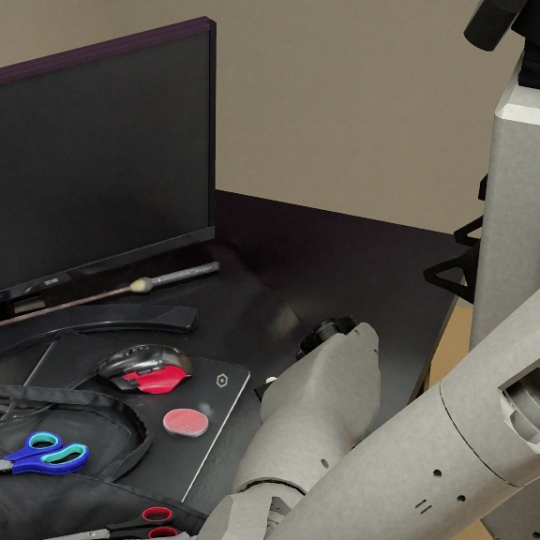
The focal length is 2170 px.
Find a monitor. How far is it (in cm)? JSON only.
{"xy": [24, 141], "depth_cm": 257.9}
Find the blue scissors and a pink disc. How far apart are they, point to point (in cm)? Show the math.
Blue scissors: pixel (30, 455), depth: about 253.8 cm
Pink disc: pixel (180, 420), depth: about 261.9 cm
Offset in the image plane: about 18.0 cm
Depth offset = 261.9 - 253.8 = 8.1 cm
Straight-line distance = sqrt(offset in the image plane^2 + depth offset^2) = sqrt(18.0^2 + 8.1^2) = 19.7 cm
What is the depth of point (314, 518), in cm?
186.1
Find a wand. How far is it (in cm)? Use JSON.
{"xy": [142, 283], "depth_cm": 284.4}
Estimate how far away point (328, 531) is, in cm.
184.9
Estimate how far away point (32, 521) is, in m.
2.454
